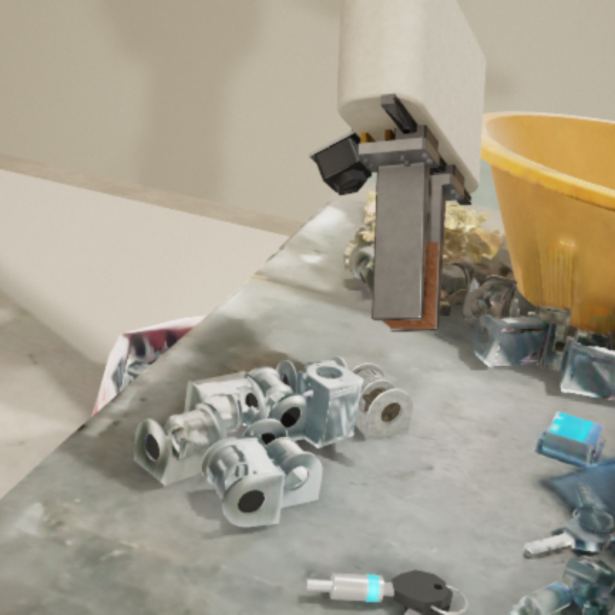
<question>How wide must the gripper open to fit around the grey metal bracket at [518, 340]? A rough figure will do.</question>
<answer>3cm.</answer>
<question>How far does the grey metal bracket at [518, 340] extend at its longest?
[A] 11cm
[B] 5cm
[C] 2cm
[D] 23cm</question>
<answer>B</answer>
<question>The grey metal bracket at [518, 340] is how far from the camera?
[A] 116cm
[B] 67cm</question>
<answer>B</answer>
